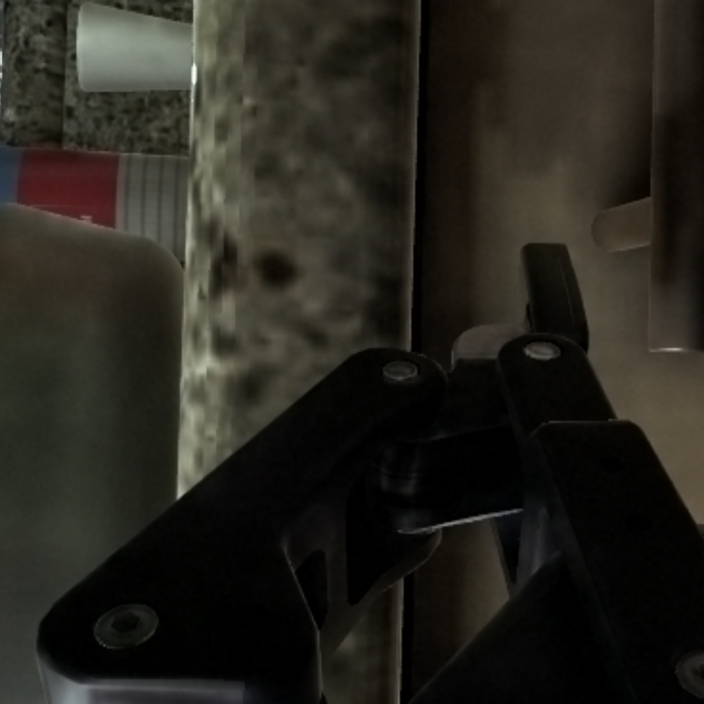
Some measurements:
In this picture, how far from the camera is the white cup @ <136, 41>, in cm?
53.8 centimeters
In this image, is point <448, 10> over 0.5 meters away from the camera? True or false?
false
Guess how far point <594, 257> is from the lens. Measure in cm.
19.7 centimeters
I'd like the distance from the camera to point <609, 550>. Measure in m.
0.083 meters
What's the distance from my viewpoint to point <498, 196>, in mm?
193 millimeters
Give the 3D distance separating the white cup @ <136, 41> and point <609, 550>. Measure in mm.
513 millimeters
